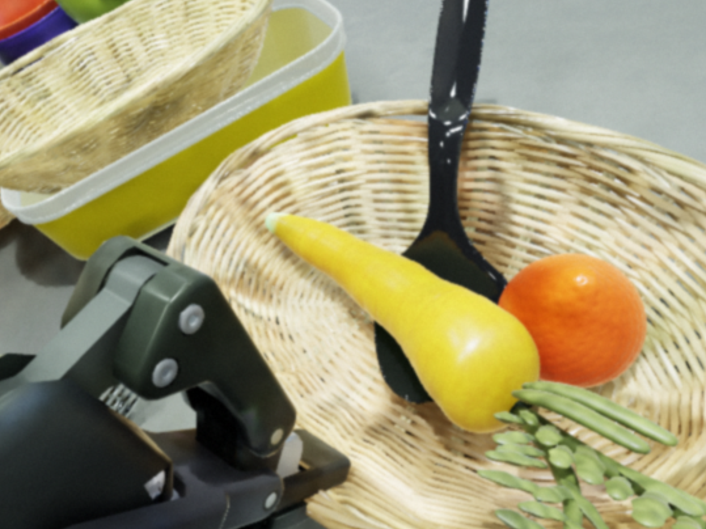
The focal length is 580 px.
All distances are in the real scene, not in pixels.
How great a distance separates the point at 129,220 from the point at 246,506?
0.860ft

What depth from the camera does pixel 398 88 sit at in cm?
40.6

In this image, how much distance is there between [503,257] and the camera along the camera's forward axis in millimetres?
257

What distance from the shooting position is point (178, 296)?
3.73 inches

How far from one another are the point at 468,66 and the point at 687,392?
14.4cm

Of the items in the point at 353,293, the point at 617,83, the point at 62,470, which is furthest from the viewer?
the point at 617,83

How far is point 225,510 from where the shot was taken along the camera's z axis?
0.391 feet

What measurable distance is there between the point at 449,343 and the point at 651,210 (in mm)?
89

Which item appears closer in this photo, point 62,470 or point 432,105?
point 62,470

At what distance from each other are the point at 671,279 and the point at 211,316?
0.559 feet

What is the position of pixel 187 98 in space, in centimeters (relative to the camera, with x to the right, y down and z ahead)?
(-9.2, -9.2, 31.0)

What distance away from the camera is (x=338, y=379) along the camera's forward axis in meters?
0.247

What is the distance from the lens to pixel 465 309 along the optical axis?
0.627 feet

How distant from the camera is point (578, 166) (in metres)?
0.233

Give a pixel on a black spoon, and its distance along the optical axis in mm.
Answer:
(455, 87), 251 mm

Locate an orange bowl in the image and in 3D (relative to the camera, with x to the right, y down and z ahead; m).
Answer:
(12,17), at (-0.443, -0.322, 0.690)

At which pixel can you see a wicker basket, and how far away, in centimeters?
[193, 73], 29.6 centimeters

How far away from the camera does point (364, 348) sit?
0.252 metres

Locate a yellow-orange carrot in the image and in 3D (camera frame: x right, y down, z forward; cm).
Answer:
(453, 331), at (2.9, 2.1, 18.7)

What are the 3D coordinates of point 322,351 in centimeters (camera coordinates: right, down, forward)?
(-1.5, 3.8, 25.6)

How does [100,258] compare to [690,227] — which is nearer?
[100,258]
